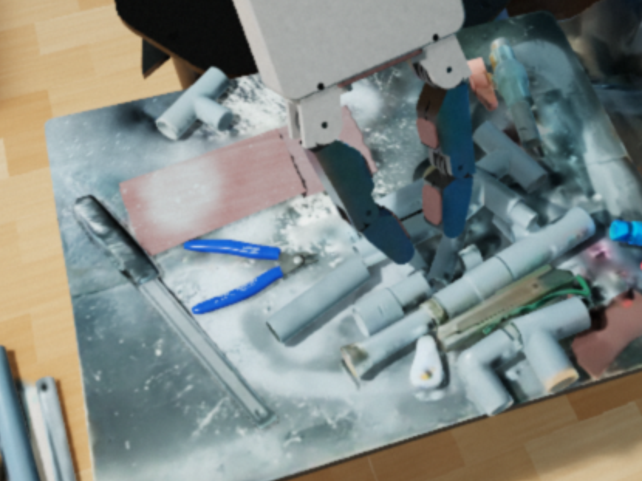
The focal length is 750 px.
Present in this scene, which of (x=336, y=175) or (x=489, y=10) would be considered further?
(x=489, y=10)

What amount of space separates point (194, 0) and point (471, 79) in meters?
0.370

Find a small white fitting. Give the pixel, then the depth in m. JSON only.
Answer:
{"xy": [423, 376], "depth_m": 0.622}

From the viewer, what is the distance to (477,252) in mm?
662

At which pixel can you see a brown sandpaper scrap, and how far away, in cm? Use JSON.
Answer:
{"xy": [605, 327], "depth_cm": 64.5}

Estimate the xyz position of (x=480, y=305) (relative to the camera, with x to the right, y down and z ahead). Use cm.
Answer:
(13.9, 5.7, 64.3)

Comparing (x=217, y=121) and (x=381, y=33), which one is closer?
(x=381, y=33)

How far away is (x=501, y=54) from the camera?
2.546 ft

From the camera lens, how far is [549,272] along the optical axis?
65.3 cm

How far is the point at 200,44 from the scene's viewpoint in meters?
0.891

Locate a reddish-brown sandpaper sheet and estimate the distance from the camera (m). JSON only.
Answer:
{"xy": [218, 195], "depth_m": 0.738}

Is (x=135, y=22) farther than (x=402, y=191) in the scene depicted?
Yes

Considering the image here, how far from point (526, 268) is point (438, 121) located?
0.171 meters

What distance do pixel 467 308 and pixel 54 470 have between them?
0.542m

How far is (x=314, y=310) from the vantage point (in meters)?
0.650

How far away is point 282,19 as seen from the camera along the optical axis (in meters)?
0.496

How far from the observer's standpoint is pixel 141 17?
91.8 centimetres

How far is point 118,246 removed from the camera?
0.707 metres

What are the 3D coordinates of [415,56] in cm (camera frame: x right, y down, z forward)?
(6.9, -13.6, 54.3)

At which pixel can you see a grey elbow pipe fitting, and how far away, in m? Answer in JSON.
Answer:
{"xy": [491, 356], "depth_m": 0.616}

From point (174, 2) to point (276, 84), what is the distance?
479 millimetres
